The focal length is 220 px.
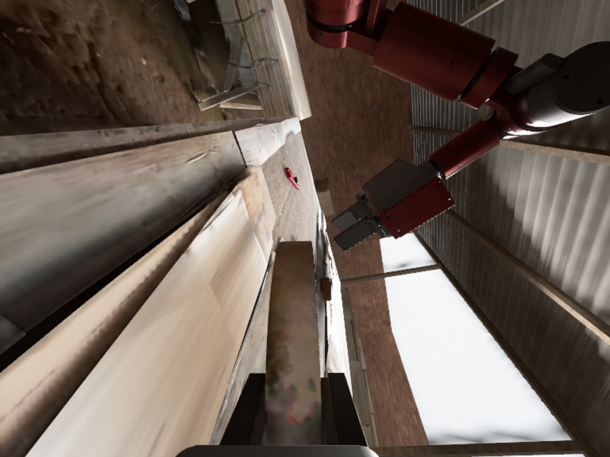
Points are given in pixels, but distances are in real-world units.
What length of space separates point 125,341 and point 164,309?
0.03 m

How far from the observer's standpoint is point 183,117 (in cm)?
156.8

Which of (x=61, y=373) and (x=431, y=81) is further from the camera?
(x=431, y=81)

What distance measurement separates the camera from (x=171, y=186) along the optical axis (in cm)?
21.5

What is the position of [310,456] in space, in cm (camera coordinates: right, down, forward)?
(0.1, 2.3, 2.3)

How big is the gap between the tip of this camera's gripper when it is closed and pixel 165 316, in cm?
12.1

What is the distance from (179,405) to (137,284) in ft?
0.30

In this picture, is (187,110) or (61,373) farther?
(187,110)

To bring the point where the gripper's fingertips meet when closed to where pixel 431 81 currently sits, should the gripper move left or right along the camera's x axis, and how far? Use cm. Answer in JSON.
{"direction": "right", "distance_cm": 15.2}

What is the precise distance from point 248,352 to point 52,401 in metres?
0.19

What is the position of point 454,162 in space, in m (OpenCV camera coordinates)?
(0.203, -0.090, 0.304)

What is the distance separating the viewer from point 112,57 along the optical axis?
108.3cm

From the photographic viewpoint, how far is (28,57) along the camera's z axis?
2.499 ft

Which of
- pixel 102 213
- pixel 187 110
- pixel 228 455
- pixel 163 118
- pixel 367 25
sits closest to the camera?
pixel 228 455

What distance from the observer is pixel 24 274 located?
108 millimetres

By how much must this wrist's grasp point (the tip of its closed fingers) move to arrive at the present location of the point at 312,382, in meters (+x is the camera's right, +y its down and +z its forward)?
(0.005, -0.021, -0.015)

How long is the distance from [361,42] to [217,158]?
0.775ft

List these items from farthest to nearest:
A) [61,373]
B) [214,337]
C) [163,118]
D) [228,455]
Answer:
[163,118]
[214,337]
[61,373]
[228,455]

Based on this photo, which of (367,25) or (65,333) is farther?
(367,25)

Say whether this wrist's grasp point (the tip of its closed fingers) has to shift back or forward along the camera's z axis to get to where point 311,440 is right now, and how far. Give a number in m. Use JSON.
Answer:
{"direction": "back", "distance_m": 0.017}

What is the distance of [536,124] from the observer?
0.791 feet

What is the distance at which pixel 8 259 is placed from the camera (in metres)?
0.10

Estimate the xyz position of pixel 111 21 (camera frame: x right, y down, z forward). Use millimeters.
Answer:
(-982, -1054, 1138)

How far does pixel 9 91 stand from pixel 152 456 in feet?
3.77

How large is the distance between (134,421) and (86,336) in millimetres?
57

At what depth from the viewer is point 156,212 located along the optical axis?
0.627ft

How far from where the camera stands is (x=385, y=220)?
0.29 meters
